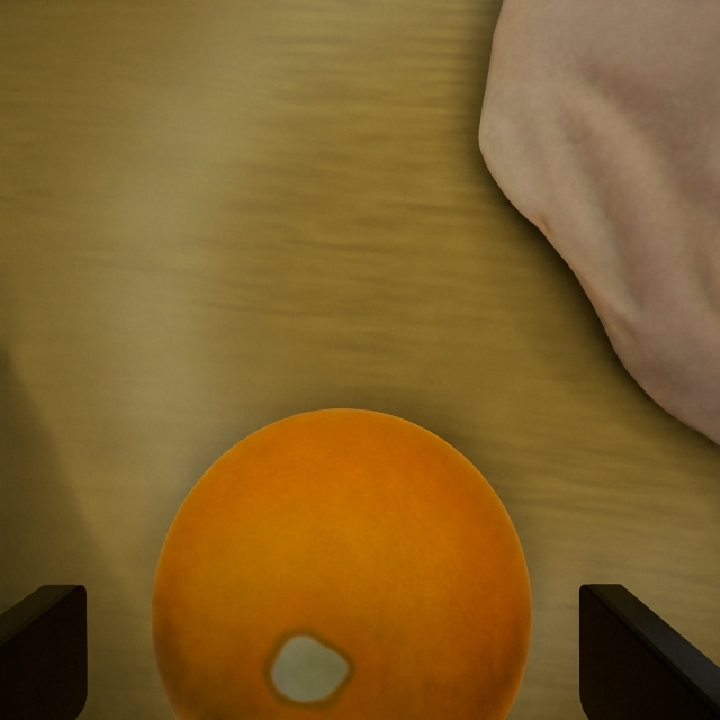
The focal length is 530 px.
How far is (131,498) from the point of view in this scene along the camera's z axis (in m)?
0.140

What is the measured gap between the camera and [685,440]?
0.138m

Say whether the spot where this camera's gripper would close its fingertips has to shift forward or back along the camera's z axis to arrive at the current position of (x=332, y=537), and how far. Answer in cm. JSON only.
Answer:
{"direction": "back", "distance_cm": 2.4}

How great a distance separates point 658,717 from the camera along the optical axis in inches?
2.63

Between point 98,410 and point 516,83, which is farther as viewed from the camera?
point 98,410

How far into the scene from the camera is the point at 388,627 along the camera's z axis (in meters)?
0.078

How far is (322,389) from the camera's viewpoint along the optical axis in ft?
0.454

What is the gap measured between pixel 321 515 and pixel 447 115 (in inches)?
4.21

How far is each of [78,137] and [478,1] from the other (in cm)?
10.9

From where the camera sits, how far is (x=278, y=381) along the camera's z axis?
0.454 feet

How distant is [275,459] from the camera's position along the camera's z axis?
0.297ft

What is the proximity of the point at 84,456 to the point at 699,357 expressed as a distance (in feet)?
0.498

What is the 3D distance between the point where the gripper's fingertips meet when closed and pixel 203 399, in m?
0.064

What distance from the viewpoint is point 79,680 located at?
8.8 cm

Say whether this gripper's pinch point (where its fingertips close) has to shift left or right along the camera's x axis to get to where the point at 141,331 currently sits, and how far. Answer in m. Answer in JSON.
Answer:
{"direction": "left", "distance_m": 0.053}

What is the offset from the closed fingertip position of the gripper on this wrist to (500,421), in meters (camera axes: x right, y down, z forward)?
(0.042, -0.033, 0.034)

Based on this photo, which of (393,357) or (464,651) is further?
(393,357)

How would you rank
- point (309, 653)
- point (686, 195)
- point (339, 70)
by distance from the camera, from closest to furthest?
1. point (309, 653)
2. point (686, 195)
3. point (339, 70)

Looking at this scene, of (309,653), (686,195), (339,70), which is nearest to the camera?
(309,653)

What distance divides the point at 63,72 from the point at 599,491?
17.8 centimetres

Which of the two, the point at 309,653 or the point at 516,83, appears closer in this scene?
the point at 309,653

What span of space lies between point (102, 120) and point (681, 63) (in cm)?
13.3

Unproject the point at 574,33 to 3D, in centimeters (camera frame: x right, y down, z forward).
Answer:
(4.5, -6.8, 11.0)

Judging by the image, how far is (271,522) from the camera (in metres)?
0.083

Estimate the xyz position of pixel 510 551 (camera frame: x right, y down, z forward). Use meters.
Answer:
(0.026, 0.034, 0.092)

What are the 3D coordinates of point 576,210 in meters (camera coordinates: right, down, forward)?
(0.048, -0.033, 0.116)

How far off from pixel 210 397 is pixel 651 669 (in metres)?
0.109
